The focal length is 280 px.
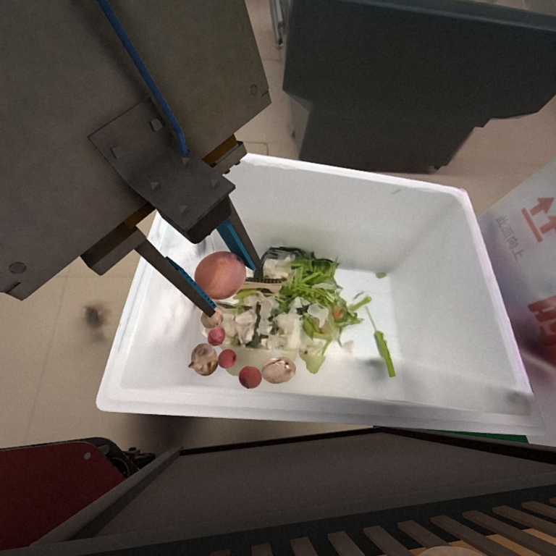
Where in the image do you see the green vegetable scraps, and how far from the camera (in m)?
(318, 287), 0.683 m

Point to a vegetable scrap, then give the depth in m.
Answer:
(292, 334), 0.657 m

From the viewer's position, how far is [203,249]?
64.7 cm

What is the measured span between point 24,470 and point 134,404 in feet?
1.62

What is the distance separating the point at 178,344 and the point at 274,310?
0.26m

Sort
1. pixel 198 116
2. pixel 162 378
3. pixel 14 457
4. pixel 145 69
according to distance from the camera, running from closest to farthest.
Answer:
pixel 145 69
pixel 198 116
pixel 162 378
pixel 14 457

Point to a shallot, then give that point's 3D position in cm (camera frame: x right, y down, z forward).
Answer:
[221, 265], at (-3.7, -0.8, 18.5)

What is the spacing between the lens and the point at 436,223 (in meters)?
0.63

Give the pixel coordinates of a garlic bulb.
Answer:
(276, 366)

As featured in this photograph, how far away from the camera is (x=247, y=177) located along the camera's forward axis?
56.6 cm

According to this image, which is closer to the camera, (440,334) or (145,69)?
(145,69)

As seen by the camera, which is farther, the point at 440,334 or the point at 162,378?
the point at 440,334

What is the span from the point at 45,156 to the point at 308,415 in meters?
0.36

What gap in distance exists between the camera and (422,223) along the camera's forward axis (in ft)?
2.10

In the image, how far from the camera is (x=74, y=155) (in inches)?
3.79

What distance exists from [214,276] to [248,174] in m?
0.43

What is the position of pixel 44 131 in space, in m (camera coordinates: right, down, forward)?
(-0.075, -0.047, 0.089)

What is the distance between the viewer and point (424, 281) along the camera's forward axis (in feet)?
2.13

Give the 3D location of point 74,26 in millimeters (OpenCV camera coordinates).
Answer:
(-61, -76, 84)

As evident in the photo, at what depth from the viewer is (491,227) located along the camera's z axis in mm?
595

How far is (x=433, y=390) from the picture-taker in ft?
1.90
